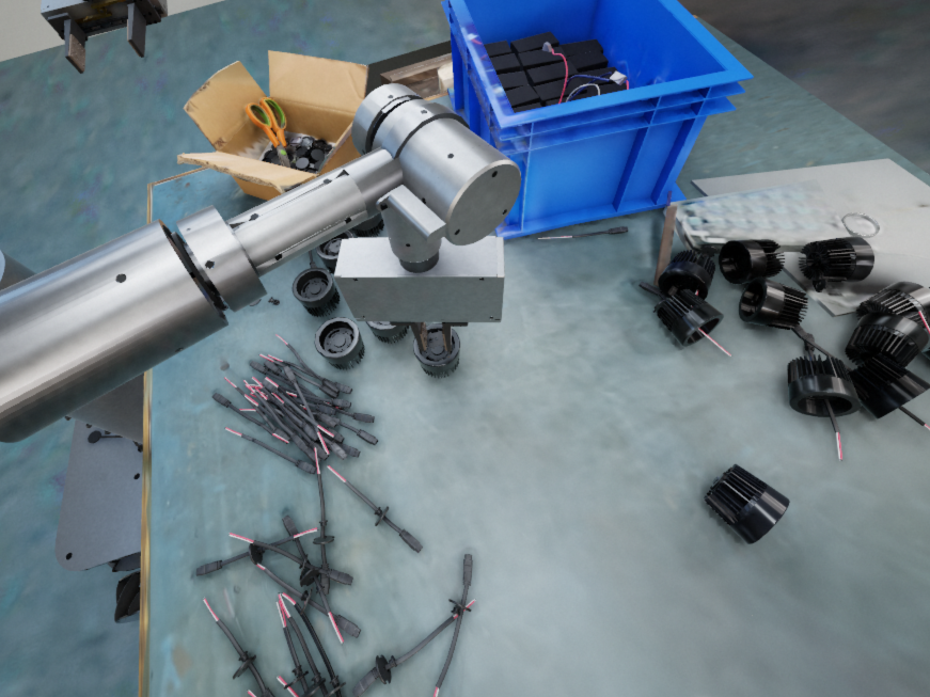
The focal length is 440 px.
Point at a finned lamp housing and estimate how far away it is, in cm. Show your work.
Position in the image: (834, 255)
Opposite edges: (830, 239), (842, 281)
Size in pixels = √((842 − 830)² + (281 − 239)²) = 44 px
Physical size ≈ 5.6 cm
Depth = focal length × physical size ÷ size in pixels = 440 × 5.6 ÷ 44 = 56.0 cm
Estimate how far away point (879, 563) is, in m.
0.440
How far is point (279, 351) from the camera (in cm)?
63.8
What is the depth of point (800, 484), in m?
0.483
